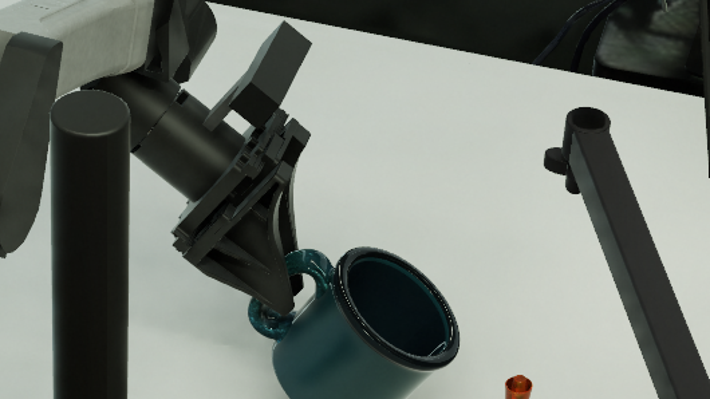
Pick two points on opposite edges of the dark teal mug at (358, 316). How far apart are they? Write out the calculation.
Real span: about 12.7 cm
Opposite edges: (281, 385), (415, 267)
Span in the image = sqrt((415 - 281)^2 + (385 - 267)^2) = 179 px
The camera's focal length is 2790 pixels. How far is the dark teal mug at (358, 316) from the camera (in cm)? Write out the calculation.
Depth = focal length * real span / span in the image = 2790 * 12.7 / 179 = 197.9 cm
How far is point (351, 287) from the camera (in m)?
1.96
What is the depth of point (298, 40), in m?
1.87
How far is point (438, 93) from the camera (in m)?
2.30
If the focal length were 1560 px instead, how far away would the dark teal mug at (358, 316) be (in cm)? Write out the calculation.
Depth = focal length * real span / span in the image = 1560 * 12.7 / 179 = 110.7 cm
